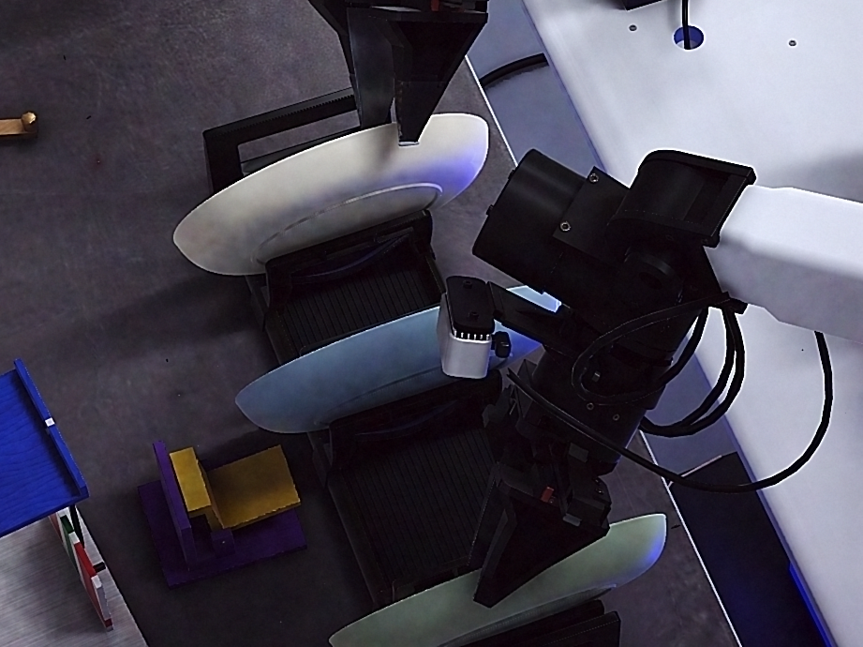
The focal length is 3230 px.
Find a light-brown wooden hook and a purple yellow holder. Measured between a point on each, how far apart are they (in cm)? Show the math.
Light-brown wooden hook: pixel (9, 131), depth ≈ 205.5 cm
Purple yellow holder: pixel (238, 490), depth ≈ 187.3 cm
Offset in the image plane ≈ 26.1 cm
Depth offset = 205.5 - 187.3 = 18.2 cm
Distance = sqrt(offset in the image plane^2 + depth offset^2) = sqrt(26.1^2 + 18.2^2) = 31.8 cm
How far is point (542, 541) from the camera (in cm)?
162.4
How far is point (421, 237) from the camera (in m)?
1.95
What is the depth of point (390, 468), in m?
1.90
